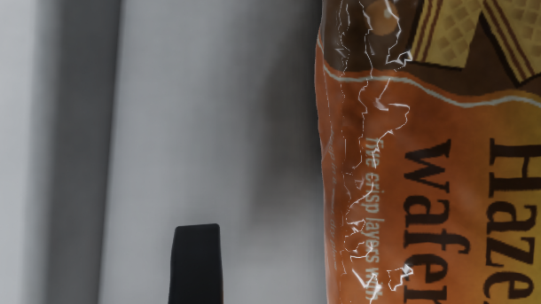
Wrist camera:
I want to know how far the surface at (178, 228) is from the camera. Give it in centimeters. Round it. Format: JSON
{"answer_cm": 16}
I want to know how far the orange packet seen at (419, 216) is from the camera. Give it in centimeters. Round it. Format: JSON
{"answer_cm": 16}
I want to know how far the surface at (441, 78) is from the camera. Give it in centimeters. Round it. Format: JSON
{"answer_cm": 15}
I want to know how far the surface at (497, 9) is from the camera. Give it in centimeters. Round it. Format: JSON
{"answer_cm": 15}
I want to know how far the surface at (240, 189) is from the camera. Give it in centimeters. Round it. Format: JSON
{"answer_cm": 19}
